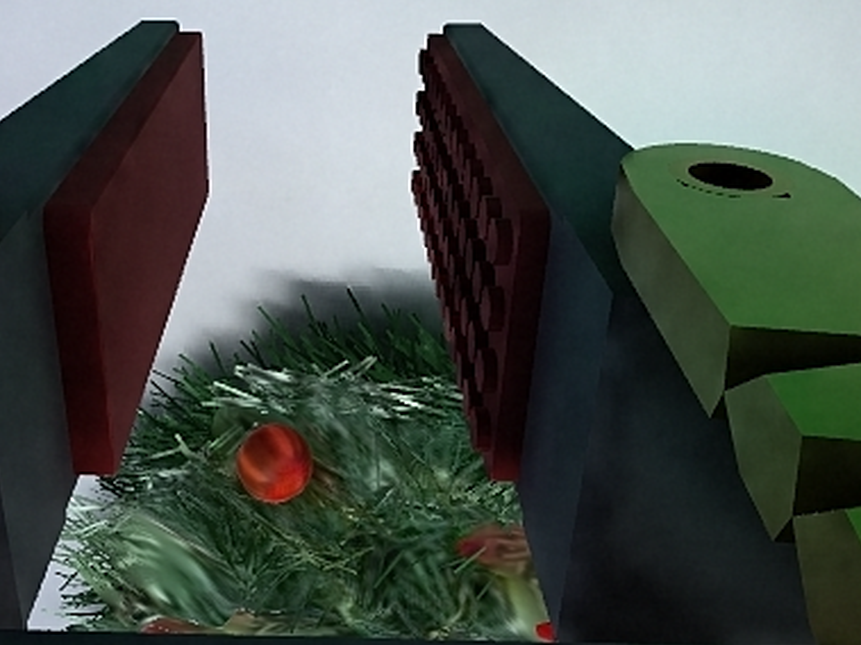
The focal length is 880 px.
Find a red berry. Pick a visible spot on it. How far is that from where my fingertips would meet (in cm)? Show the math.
Where the fingertips would meet: at (309, 121), depth ≈ 10.9 cm
Red berry: at (271, 457), depth ≈ 26.3 cm
Forward = object depth - fingertip depth = 26.3 - 10.9 = 15.4 cm
Right of the fingertips ≈ -1.0 cm
Down from the fingertips ≈ 8.2 cm
Distance = √(forward² + right² + down²) = √(15.4² + (-1.0)² + 8.2²) = 17.5 cm
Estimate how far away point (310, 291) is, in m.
0.32
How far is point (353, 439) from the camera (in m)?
0.27
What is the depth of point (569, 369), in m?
0.05
